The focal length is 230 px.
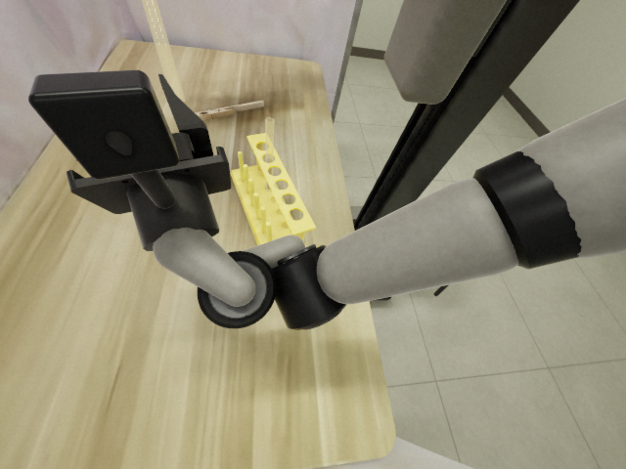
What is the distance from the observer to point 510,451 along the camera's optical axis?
933mm

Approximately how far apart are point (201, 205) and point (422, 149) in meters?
0.571

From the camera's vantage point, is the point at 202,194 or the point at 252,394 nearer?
the point at 202,194

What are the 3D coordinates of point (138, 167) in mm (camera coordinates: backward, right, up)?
(-123, -91, 35)

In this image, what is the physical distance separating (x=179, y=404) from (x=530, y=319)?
1644 mm

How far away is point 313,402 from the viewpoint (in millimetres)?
313

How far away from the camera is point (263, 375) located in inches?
12.59

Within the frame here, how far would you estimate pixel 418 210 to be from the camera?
14.5 centimetres

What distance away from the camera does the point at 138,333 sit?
12.74 inches

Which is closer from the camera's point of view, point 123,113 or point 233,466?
point 123,113

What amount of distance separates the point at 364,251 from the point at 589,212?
104 millimetres

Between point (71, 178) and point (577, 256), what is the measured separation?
293mm

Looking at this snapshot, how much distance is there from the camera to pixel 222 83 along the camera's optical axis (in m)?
0.654

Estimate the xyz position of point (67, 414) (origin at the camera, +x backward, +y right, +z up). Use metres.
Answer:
(-0.273, -0.285, -0.210)

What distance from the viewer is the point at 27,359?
0.961ft

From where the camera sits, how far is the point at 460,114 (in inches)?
19.98

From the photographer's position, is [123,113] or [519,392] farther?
[519,392]
